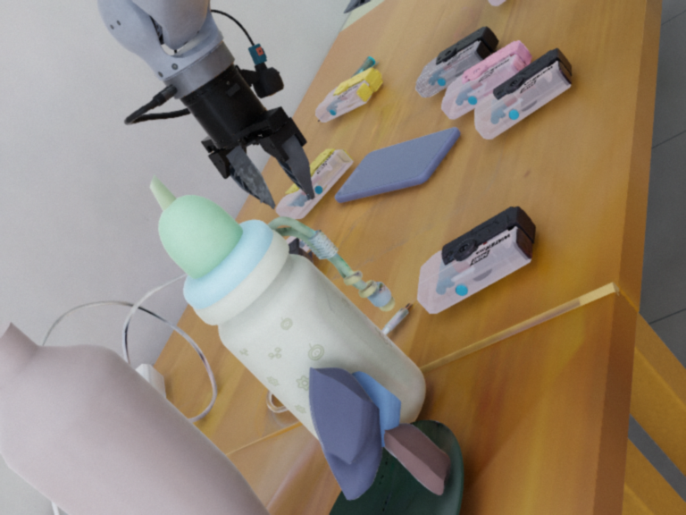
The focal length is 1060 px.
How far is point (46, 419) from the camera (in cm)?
56.7
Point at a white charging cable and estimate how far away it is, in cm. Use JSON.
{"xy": [140, 300], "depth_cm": 90.8}
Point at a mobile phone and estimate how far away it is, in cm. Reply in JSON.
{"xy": [422, 156], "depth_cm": 103.4}
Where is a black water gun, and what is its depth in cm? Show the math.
Position in the image: (499, 248)
Edge pixels: (417, 294), (535, 225)
Apparent size = √((535 - 417)² + (294 - 225)²) = 137 px
True size ≈ 10.0 cm
Depth = focal length · true size / apparent size = 1060 · 10.0 / 137 = 77.4 cm
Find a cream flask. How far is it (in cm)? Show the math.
Position in the image: (295, 321)
Edge pixels: (230, 351), (335, 245)
Apparent size = √((335 - 230)² + (351 - 245)²) = 149 px
True size ≈ 9.8 cm
Depth = focal length · true size / apparent size = 1060 · 9.8 / 149 = 69.7 cm
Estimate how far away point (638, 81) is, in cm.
84.7
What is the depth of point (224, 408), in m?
0.94
